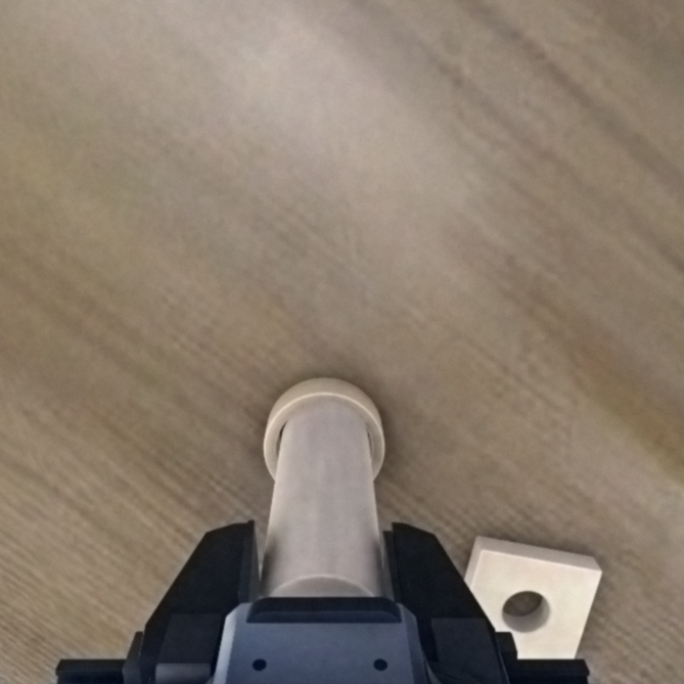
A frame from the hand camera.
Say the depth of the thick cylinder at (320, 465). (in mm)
195
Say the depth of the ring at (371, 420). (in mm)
239
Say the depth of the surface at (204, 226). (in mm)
234
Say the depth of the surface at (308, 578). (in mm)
152
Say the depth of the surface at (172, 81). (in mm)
219
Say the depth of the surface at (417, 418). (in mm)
256
